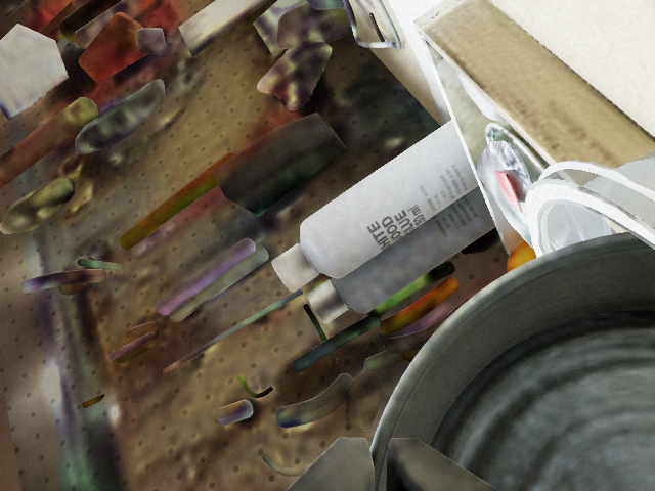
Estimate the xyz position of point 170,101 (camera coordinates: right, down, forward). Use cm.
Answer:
(-19.0, -17.4, 91.4)

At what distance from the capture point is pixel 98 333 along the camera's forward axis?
775 millimetres

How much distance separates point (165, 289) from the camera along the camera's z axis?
767 millimetres

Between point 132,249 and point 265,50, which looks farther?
point 265,50

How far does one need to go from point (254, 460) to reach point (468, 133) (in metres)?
0.338

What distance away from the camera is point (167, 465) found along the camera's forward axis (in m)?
0.665

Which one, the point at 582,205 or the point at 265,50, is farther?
the point at 265,50

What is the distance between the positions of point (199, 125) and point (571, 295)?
30.76 inches

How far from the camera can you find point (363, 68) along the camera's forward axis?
0.806 meters

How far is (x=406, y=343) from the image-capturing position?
23.74 inches

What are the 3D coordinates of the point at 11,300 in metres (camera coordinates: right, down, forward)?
(-0.358, 0.062, 0.856)

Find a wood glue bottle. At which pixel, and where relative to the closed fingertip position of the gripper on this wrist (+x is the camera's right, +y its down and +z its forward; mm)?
[409, 182], offset (51, -76, 418)

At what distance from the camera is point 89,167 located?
916 millimetres

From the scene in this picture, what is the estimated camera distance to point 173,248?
79.2 centimetres

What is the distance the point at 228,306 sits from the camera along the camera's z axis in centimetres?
72.4

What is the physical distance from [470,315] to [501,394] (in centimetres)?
3.1

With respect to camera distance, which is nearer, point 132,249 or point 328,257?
point 328,257

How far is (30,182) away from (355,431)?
57.1cm
